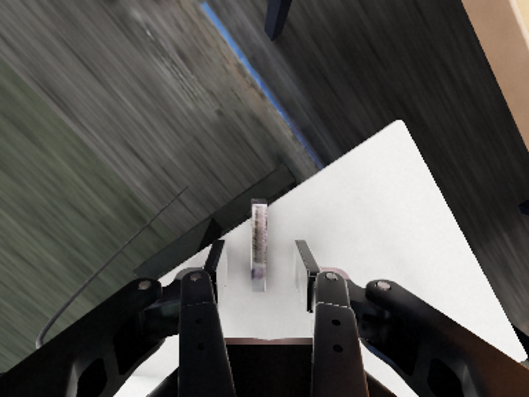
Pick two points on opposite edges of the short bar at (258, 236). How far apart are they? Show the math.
Physical size ≈ 5.8 cm
Endpoints: (258, 198), (258, 291)
Apparent size = 291 - 198 = 93 px
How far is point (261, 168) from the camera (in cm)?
85.4
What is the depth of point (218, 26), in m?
0.731
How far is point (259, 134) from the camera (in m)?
0.821
